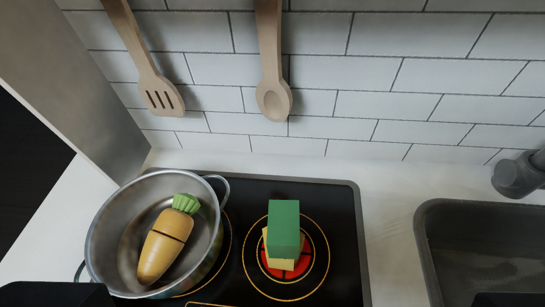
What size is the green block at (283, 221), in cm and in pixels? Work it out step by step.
Real span ~ 5.0 cm
Endpoints: (282, 258), (284, 199)
Span in pixels = sqrt((284 - 282)**2 + (258 - 199)**2) = 59 px
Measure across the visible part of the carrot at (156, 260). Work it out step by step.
Real span ~ 2.9 cm
Endpoints: (141, 254), (169, 265)
Span in pixels = sqrt((169 - 141)**2 + (265 - 254)**2) = 30 px
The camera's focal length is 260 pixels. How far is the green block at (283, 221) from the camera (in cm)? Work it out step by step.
Distance from the camera = focal length * real span / span in pixels = 260 * 5.0 / 59 = 22.0 cm
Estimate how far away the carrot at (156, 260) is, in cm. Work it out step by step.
Distance from the camera = focal length * real span / span in pixels = 260 * 2.9 / 30 = 25.1 cm
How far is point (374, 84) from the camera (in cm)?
24.4
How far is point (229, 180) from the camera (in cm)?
32.3
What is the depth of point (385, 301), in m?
0.239
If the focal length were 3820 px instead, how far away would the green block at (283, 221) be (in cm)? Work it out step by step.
Distance from the camera = focal length * real span / span in pixels = 3820 * 5.0 / 59 = 323.7 cm
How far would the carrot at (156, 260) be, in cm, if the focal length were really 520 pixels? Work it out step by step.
Distance from the camera = focal length * real span / span in pixels = 520 * 2.9 / 30 = 50.3 cm
